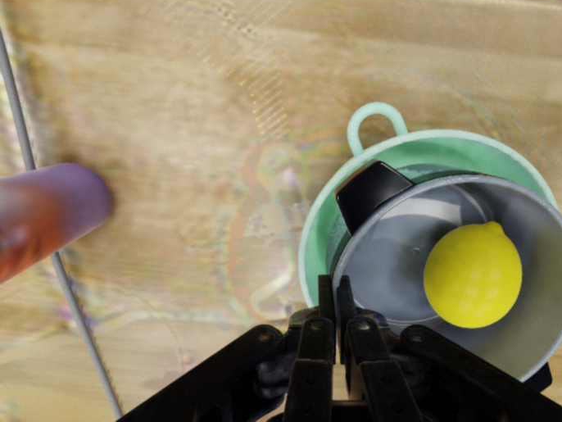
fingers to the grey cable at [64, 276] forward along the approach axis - 7 cm
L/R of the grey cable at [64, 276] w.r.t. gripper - left
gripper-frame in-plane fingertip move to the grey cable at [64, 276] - 20 cm left, then 3 cm down
